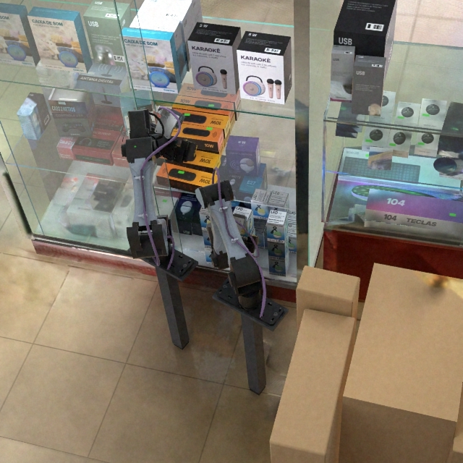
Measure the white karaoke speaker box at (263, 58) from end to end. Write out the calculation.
Actual size ≈ 19.1 cm
Endpoints: (263, 33), (264, 101)
Apparent size = √((264 - 263)² + (101 - 33)²) = 68 px
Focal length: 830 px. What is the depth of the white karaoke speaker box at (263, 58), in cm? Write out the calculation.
Depth = focal length · actual size / apparent size = 830 · 19.1 / 68 = 233.1 cm
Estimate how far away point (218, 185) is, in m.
2.35
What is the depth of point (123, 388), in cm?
277.0
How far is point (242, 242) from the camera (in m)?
2.30
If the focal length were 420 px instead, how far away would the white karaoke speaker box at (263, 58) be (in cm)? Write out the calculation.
Depth = focal length · actual size / apparent size = 420 · 19.1 / 68 = 118.0 cm
